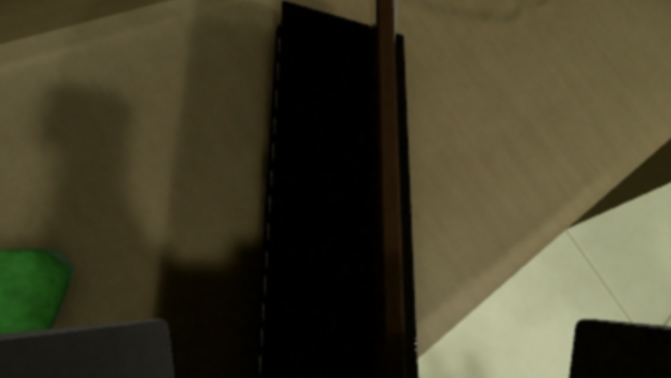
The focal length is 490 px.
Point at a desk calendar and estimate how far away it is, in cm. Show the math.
Location: (356, 156)
Endpoints: (263, 241), (413, 241)
Size in the image = 413 - 263 = 150 px
Actual size ≈ 7.4 cm
Depth = focal length × actual size / size in the image = 490 × 7.4 / 150 = 24.2 cm
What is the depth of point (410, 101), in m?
0.300
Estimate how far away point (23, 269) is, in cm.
18.3
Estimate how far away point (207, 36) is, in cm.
26.0
